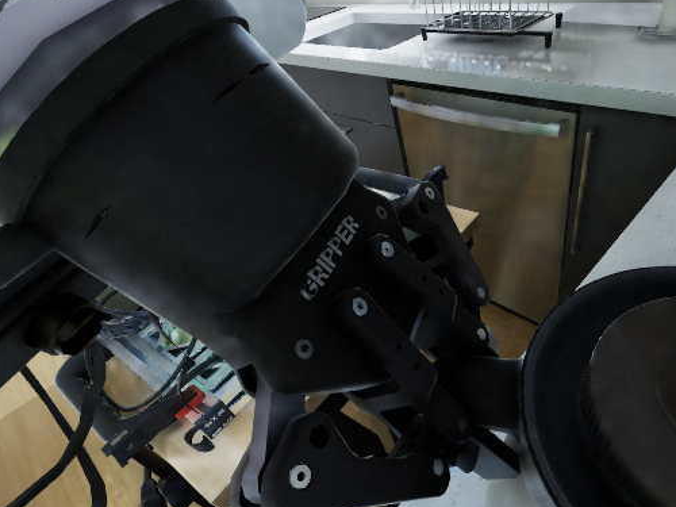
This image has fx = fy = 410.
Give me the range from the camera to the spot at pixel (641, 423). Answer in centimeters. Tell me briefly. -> Somewhere near 9.7 centimeters.
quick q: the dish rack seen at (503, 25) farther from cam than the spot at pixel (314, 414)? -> Yes.
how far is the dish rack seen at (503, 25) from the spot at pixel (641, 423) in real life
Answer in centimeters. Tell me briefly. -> They're about 129.1 centimeters apart.
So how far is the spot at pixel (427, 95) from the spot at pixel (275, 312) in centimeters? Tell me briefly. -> Approximately 118.6 centimeters.
